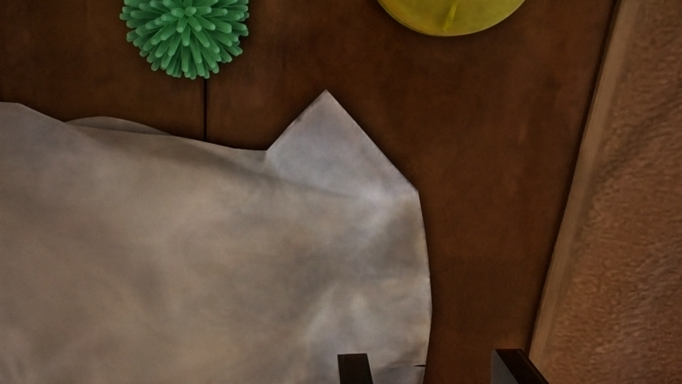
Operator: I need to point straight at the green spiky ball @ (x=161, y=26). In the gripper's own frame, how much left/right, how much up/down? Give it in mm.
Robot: 75 mm to the left, then 95 mm up
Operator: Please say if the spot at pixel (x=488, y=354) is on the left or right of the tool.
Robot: right
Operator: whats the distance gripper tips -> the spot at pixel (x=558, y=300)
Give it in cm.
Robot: 11.8 cm
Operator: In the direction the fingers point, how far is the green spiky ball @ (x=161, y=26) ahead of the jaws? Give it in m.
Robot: 0.049 m
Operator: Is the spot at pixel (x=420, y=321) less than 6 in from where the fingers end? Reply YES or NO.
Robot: YES
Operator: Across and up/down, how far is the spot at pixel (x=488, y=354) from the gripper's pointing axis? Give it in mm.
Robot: 46 mm to the right, then 37 mm down
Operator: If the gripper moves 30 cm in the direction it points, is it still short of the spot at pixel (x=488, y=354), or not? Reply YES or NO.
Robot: NO
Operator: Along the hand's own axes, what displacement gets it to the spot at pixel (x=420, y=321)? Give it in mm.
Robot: 14 mm to the right, then 17 mm down, then 95 mm forward
